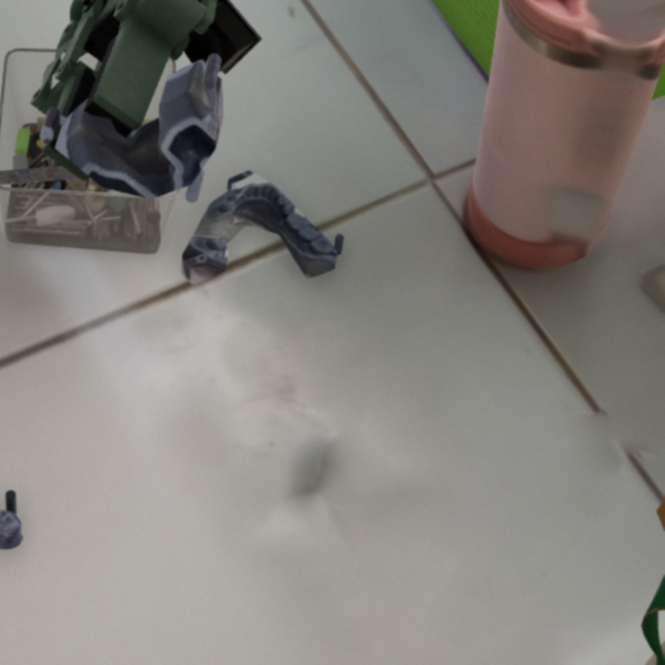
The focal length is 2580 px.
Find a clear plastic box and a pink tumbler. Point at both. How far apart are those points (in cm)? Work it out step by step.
Clear plastic box: pixel (91, 224), depth ≈ 137.7 cm
Pink tumbler: pixel (557, 200), depth ≈ 134.6 cm
Gap across the image ≈ 24.4 cm
Depth gap = 137.7 - 134.6 = 3.1 cm
Straight-line distance = √(gap across the image² + depth gap²) = √(24.4² + 3.1²) = 24.6 cm
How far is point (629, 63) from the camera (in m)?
1.250
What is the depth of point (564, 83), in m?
1.264
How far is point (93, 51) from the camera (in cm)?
115.5
